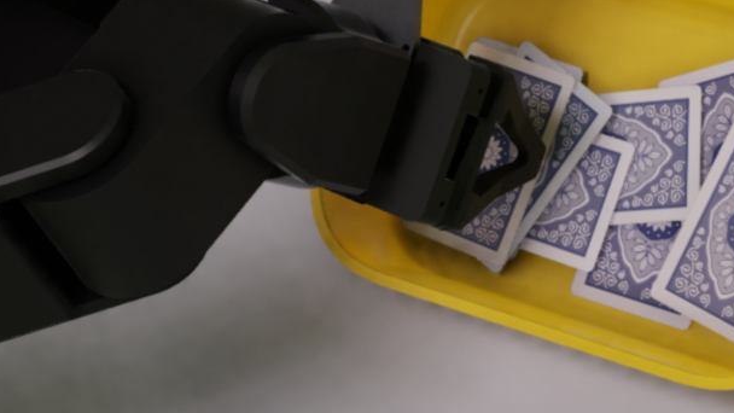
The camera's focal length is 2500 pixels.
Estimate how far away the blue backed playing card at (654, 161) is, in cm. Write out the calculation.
True size ≈ 5.7 cm
Edge pixels: (648, 89), (660, 221)
Size in pixels = √((660 − 648)² + (221 − 89)²) = 133 px
Depth = focal length × true size ÷ size in pixels = 2500 × 5.7 ÷ 133 = 107.1 cm
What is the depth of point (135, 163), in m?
0.841
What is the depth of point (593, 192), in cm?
105.1
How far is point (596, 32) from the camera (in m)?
1.072
